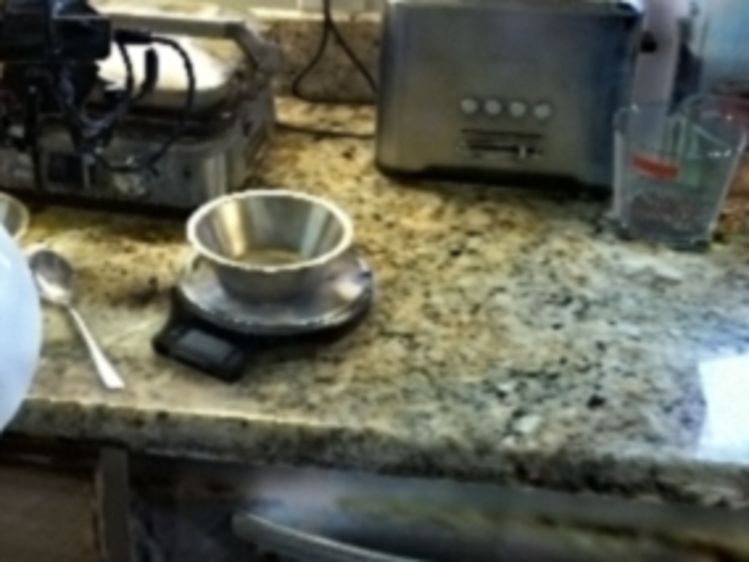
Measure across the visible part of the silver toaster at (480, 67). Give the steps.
Physical size: about 24.5 cm
Edges: (377, 61), (634, 77)
Size in the image = sqrt((634 - 377)^2 + (77 - 61)^2) = 257 px
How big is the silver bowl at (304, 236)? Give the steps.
Physical size: about 12.6 cm
Edges: (193, 246), (347, 246)
Size in the image = 347 - 193 = 154 px
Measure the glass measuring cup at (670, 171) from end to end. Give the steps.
Physical size: about 10.4 cm
Edges: (615, 171), (735, 171)
Size in the image = 735 - 615 = 120 px
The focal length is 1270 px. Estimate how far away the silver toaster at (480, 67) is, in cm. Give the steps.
Distance = focal length * physical size / size in the image = 1270 * 24.5 / 257 = 121.1 cm
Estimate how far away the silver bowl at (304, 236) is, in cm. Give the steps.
Distance = focal length * physical size / size in the image = 1270 * 12.6 / 154 = 103.9 cm
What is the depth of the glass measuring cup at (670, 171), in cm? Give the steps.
Distance = focal length * physical size / size in the image = 1270 * 10.4 / 120 = 110.1 cm
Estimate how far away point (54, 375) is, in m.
1.027
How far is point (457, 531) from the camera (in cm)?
99.7
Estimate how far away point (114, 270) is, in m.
1.171
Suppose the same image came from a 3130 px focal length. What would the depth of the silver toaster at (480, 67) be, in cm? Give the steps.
Distance = focal length * physical size / size in the image = 3130 * 24.5 / 257 = 298.4 cm
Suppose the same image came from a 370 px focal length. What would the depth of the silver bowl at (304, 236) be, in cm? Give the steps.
Distance = focal length * physical size / size in the image = 370 * 12.6 / 154 = 30.3 cm
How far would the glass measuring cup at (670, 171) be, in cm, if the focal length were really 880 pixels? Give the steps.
Distance = focal length * physical size / size in the image = 880 * 10.4 / 120 = 76.3 cm
